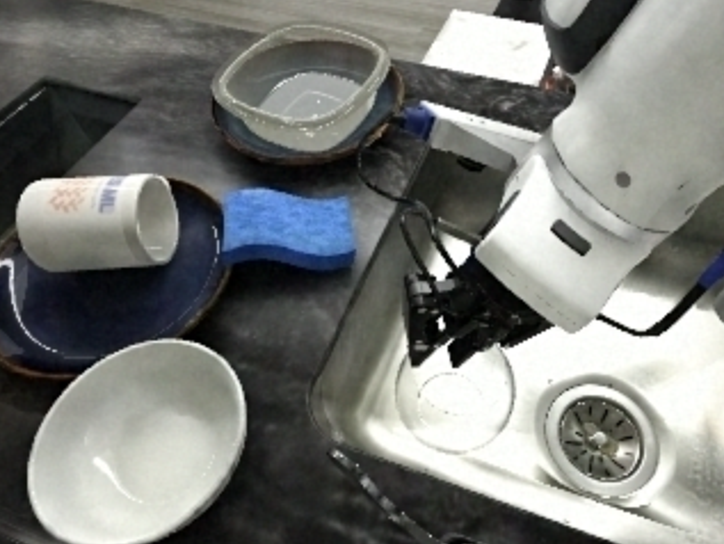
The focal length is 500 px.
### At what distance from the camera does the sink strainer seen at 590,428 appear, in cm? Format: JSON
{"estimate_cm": 53.0}

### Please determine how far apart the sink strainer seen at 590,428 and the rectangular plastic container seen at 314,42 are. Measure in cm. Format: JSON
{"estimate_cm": 55.5}

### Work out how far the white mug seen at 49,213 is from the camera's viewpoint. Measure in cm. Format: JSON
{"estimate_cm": 43.4}

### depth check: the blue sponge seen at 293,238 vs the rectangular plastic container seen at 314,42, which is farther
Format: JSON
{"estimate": "rectangular plastic container"}

